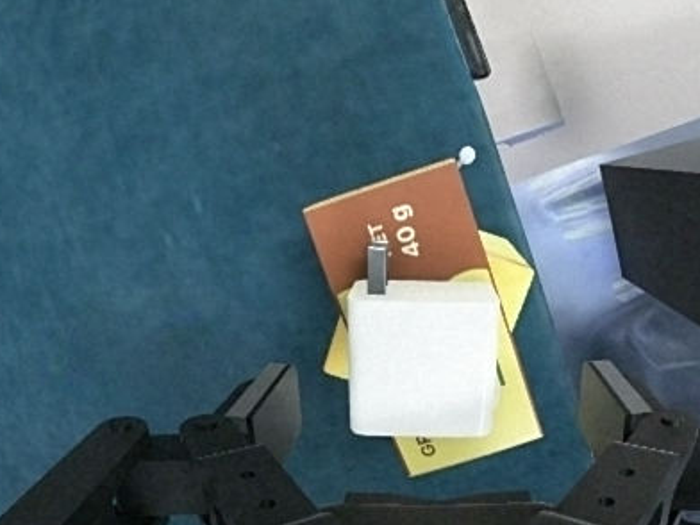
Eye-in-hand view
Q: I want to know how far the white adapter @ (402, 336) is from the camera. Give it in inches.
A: Its depth is about 6.8 in.
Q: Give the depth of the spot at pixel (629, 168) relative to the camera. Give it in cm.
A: It's 46.1 cm away.
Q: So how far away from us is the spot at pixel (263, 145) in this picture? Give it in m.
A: Roughly 0.284 m.
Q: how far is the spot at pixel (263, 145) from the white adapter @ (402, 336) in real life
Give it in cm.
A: 15.6 cm
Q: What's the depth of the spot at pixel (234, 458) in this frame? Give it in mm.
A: The depth is 86 mm.
